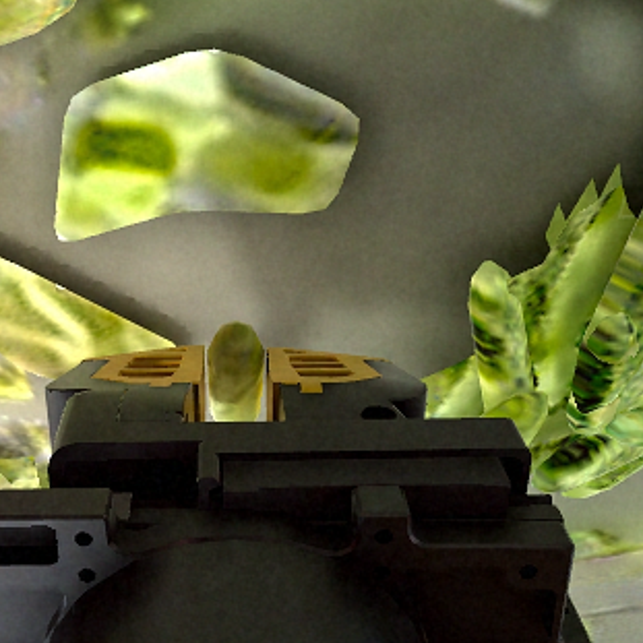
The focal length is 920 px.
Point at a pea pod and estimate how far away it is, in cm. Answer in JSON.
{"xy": [228, 354], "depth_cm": 19.8}
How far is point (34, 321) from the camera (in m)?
0.24
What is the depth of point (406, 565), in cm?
12.4
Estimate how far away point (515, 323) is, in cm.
21.2
